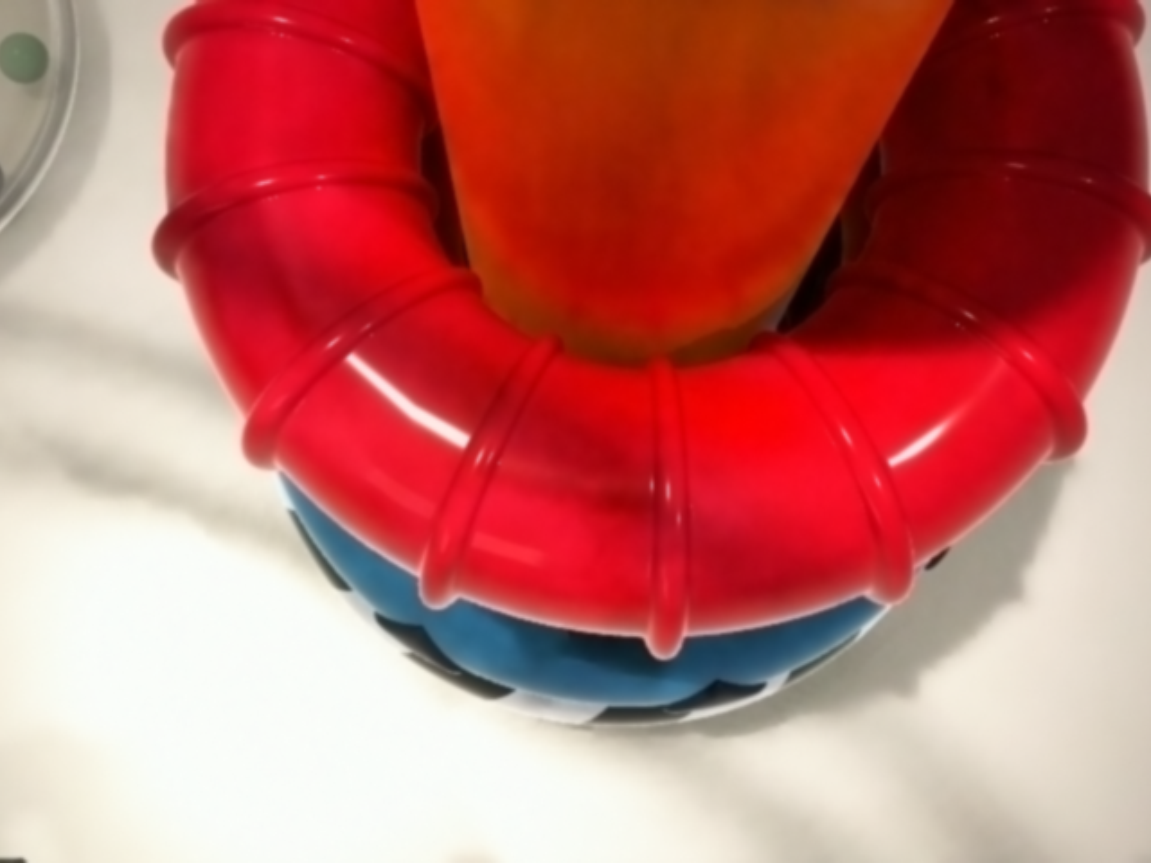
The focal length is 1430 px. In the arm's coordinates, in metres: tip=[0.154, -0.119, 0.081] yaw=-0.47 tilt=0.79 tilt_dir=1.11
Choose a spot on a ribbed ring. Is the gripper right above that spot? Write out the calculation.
Ribbed ring: pixel (369, 299)
Where the gripper would land: (608, 780)
Gap right in the image ≈ -0.024 m
Gap up in the image ≈ 0.041 m
Image right, in the arm's axes = (cos(yaw), sin(yaw)) = (cos(-0.47), sin(-0.47)) = (0.892, -0.453)
Image up, in the arm's axes = (-sin(yaw), cos(yaw)) = (0.453, 0.892)
Move = gap right × image right + gap up × image up = -0.024 × (0.892, -0.453) + 0.041 × (0.453, 0.892) = (-0.003, 0.047) m
Target = tip + move = (0.154, -0.119) + (-0.003, 0.047) = (0.151, -0.072) m
Length of the move = √((-0.003)² + 0.047²) = 0.047 m
Lined up (within 0.02 m)? 0.047 ≥ 0.02, so no
